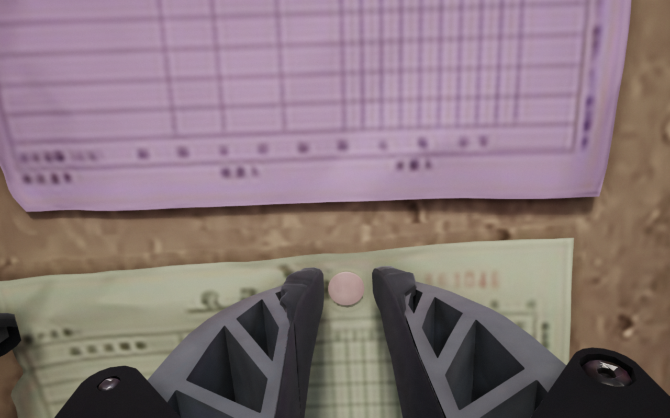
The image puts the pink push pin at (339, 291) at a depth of 131mm.
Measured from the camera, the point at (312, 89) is 117mm away.
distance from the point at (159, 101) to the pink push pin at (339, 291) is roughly 72mm
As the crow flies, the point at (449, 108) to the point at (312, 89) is 36mm.
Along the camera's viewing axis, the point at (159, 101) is 117mm out.
